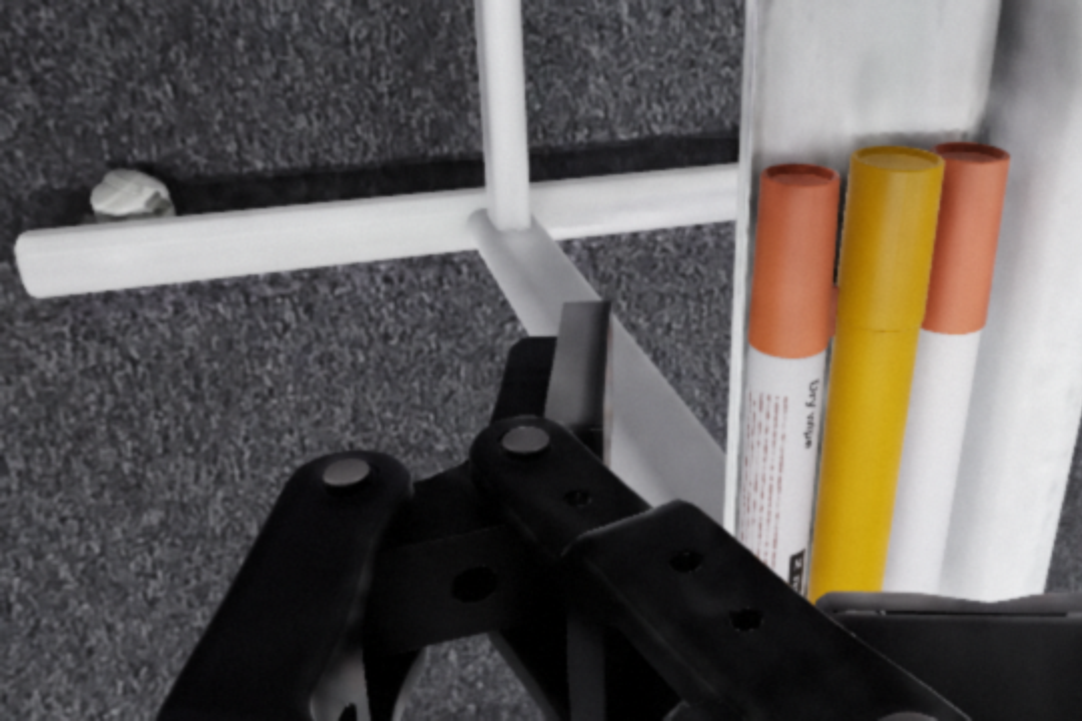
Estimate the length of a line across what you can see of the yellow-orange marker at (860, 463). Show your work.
Actual size ≈ 1.9 cm
Edge pixels: (821, 458), (899, 469)
Apparent size = sqrt((899 - 821)^2 + (469 - 458)^2) = 79 px
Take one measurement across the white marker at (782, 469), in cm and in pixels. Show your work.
Actual size ≈ 1.8 cm
Edge pixels: (741, 466), (815, 472)
Apparent size = sqrt((815 - 741)^2 + (472 - 466)^2) = 74 px
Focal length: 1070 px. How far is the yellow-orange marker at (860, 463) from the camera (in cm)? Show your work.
Depth = focal length * actual size / apparent size = 1070 * 1.9 / 79 = 25.7 cm
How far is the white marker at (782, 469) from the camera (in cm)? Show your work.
Depth = focal length * actual size / apparent size = 1070 * 1.8 / 74 = 26.0 cm
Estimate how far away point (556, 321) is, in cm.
71.3
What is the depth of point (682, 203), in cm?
98.6
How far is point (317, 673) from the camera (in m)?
0.086
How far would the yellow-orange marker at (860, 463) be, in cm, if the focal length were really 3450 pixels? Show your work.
Depth = focal length * actual size / apparent size = 3450 * 1.9 / 79 = 83.0 cm
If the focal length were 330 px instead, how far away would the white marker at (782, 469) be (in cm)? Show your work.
Depth = focal length * actual size / apparent size = 330 * 1.8 / 74 = 8.0 cm
